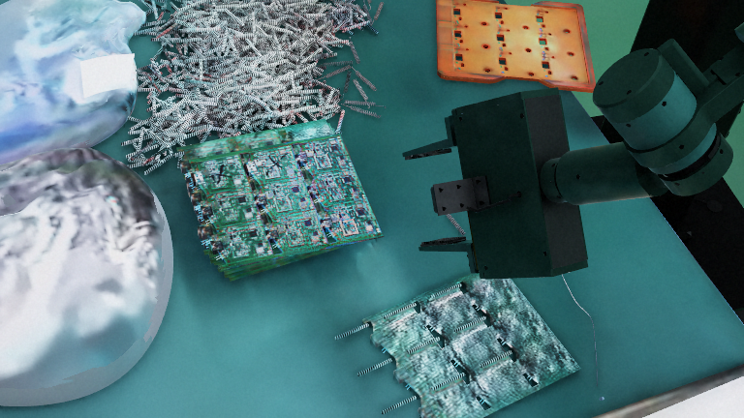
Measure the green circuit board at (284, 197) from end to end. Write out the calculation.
Physical size: about 18.2 cm
Opposite edges: (202, 215), (361, 182)
Size in the image = sqrt((361 - 202)^2 + (215 - 182)^2) = 162 px
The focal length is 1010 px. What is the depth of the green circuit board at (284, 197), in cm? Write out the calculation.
Distance = focal length * physical size / size in the image = 1010 * 18.2 / 162 = 113.5 cm
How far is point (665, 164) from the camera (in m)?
0.68
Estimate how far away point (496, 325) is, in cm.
110.4
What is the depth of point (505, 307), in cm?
112.3
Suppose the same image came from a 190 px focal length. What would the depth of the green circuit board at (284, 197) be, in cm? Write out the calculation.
Distance = focal length * physical size / size in the image = 190 * 18.2 / 162 = 21.3 cm
